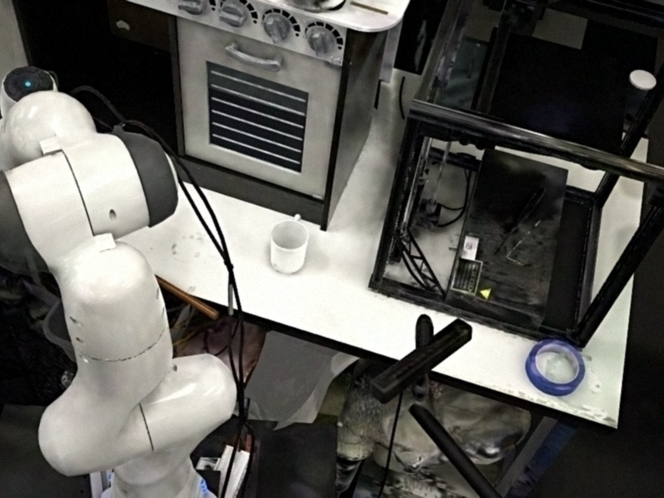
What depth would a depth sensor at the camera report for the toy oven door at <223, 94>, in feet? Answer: 4.9
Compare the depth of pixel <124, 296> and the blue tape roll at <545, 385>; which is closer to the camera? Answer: pixel <124, 296>
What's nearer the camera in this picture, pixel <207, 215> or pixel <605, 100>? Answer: pixel <605, 100>
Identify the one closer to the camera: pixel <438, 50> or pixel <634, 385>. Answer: pixel <438, 50>
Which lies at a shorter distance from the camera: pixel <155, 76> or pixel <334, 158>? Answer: pixel <334, 158>
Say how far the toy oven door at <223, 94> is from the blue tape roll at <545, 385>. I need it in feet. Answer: 2.5
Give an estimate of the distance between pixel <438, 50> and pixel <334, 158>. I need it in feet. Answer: 1.0
